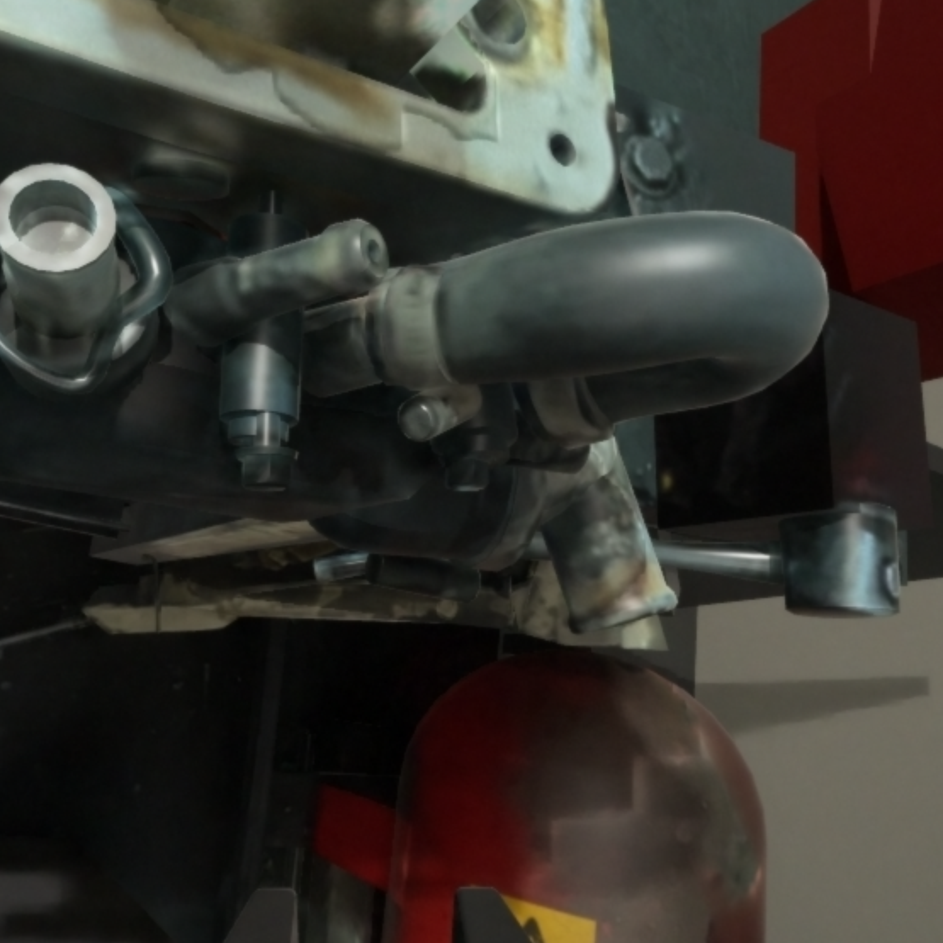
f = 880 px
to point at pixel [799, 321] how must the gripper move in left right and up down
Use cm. 6.5 centimetres to the right, then 4.7 centimetres up
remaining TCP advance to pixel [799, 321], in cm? 6.5 centimetres
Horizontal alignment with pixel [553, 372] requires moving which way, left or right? Right
